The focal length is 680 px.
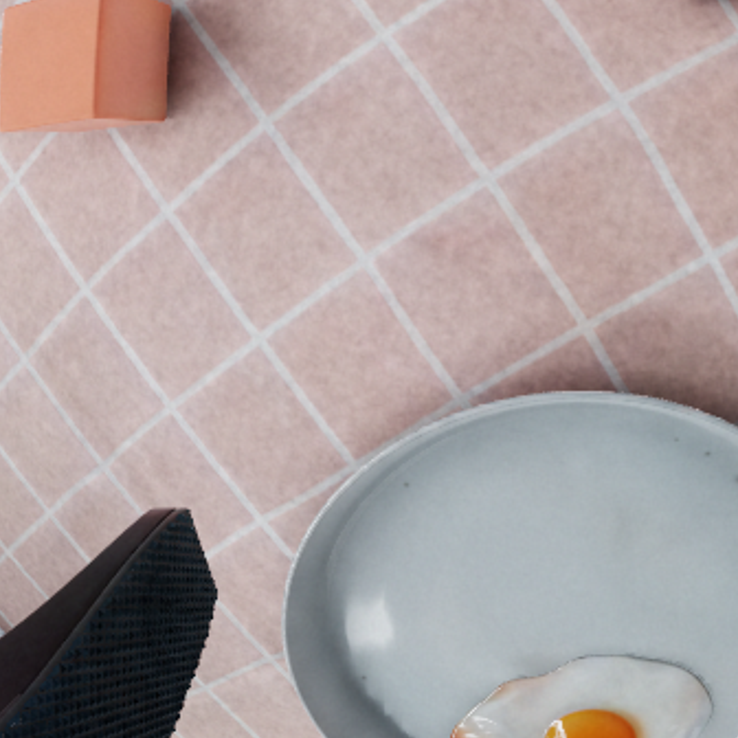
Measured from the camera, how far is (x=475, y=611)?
201 mm

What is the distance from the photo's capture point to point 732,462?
167mm

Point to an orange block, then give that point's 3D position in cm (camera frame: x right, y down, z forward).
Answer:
[99, 45], at (-6.7, -7.9, 14.5)

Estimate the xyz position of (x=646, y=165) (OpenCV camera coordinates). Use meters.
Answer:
(0.068, -0.053, 0.156)

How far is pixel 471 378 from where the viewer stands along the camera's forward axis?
184mm

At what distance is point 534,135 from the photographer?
16.1 centimetres

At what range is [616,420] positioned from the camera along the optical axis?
17.3cm

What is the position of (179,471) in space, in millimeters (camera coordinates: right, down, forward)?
(-63, 32, 215)

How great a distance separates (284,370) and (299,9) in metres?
0.101

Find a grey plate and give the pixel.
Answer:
(618,486)

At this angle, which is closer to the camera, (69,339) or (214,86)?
(214,86)

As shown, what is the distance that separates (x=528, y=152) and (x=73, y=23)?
119 mm

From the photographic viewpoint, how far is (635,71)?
15.0 centimetres

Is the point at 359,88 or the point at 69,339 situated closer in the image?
the point at 359,88

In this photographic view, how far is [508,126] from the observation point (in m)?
0.162

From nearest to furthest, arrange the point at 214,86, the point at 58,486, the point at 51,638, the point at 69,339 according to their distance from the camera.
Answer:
the point at 51,638, the point at 214,86, the point at 69,339, the point at 58,486

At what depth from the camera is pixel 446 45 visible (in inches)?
6.28

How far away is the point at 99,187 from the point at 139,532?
134 millimetres

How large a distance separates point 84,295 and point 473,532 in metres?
0.142
